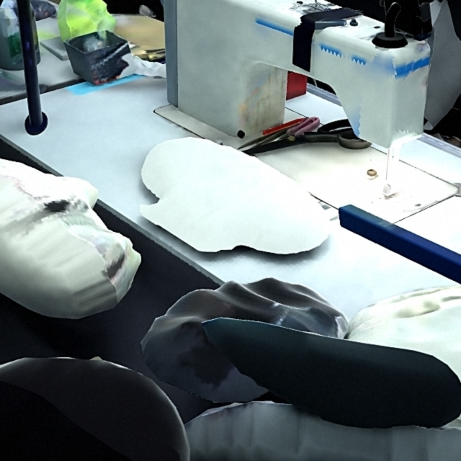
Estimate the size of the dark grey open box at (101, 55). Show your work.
True span ≈ 10.8 cm
Opposite edges: (71, 65), (129, 47)
Apparent span = √((129 − 71)² + (65 − 47)²) = 61 px
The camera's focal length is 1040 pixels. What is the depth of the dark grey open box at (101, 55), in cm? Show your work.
Distance from the camera = focal length × true span ÷ apparent span = 1040 × 10.8 ÷ 61 = 184.1 cm
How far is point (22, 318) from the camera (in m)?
1.384
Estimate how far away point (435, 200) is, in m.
1.458
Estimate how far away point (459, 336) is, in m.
1.149
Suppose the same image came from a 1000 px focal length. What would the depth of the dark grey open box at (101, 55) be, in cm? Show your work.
Distance from the camera = focal length × true span ÷ apparent span = 1000 × 10.8 ÷ 61 = 177.0 cm
